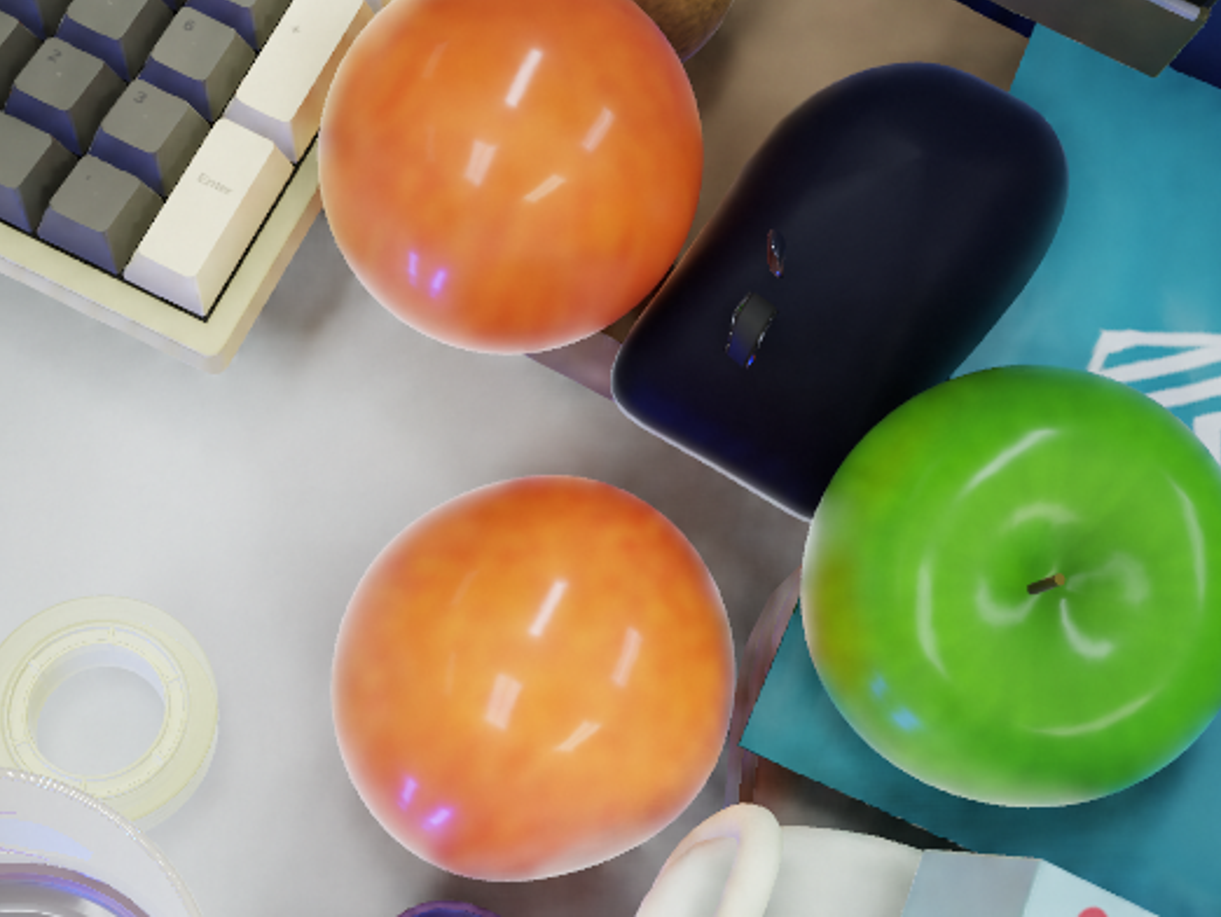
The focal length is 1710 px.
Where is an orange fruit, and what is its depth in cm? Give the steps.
Location: (513, 688)
Opposite edges: (334, 727), (729, 628)
Span in pixels = √((729 − 334)² + (727 − 628)²) = 407 px
True span ≈ 7.3 cm
Distance from the camera = focal length × true span / span in pixels = 1710 × 7.3 / 407 = 30.7 cm
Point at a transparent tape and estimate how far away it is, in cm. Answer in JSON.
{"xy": [146, 789], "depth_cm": 32.3}
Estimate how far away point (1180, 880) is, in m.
0.314
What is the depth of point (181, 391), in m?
0.376
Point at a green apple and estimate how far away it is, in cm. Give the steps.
Location: (992, 508)
Opposite edges: (1028, 364), (1028, 807)
Span in pixels = 807 − 364 = 443 px
True span ≈ 7.6 cm
Distance from the camera = focal length × true span / span in pixels = 1710 × 7.6 / 443 = 29.3 cm
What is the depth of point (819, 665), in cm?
30.7
